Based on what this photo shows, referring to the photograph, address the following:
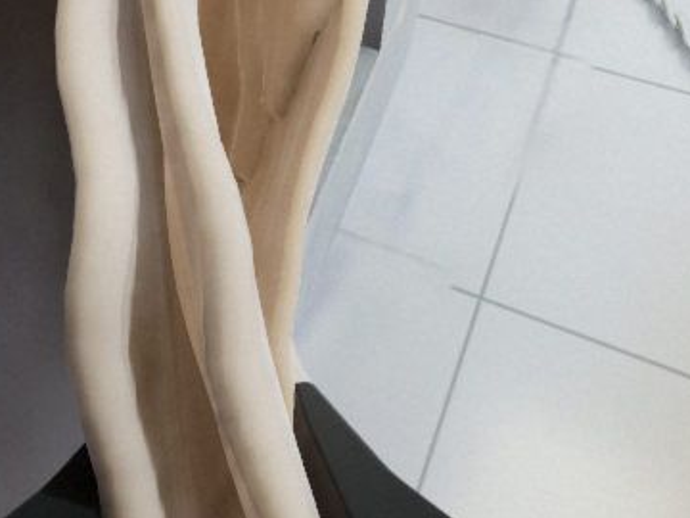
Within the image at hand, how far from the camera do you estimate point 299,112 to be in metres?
0.16

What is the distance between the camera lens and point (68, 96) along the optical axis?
7.2 cm

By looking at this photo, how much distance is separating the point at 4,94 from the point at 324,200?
8.93 inches

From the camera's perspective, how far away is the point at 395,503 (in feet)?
0.25

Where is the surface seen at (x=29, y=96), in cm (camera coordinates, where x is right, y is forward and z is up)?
(-10.5, 20.4, 5.4)

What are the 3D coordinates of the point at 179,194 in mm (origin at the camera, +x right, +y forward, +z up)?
(-21, 80, 8)

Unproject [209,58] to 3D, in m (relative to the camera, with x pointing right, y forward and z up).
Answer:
(-0.052, 0.245, 0.078)

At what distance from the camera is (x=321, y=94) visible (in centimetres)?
13.9

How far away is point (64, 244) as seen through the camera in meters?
0.24

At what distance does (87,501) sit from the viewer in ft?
0.24

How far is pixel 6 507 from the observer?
0.21 meters

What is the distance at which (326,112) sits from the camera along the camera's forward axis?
0.451ft

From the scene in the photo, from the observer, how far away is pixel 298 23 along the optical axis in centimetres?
14.9
